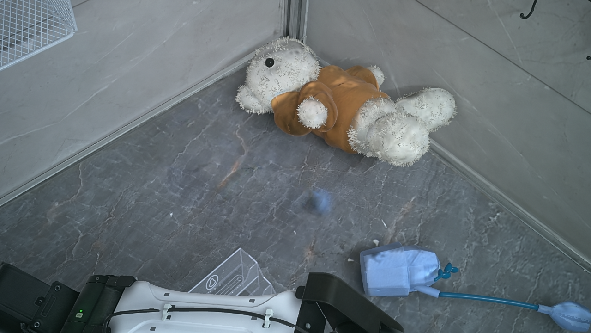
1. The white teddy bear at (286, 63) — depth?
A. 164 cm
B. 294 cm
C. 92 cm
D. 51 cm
C
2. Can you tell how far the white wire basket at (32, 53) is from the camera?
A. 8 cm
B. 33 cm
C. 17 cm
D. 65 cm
D
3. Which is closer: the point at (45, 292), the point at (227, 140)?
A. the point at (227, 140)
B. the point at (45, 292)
B
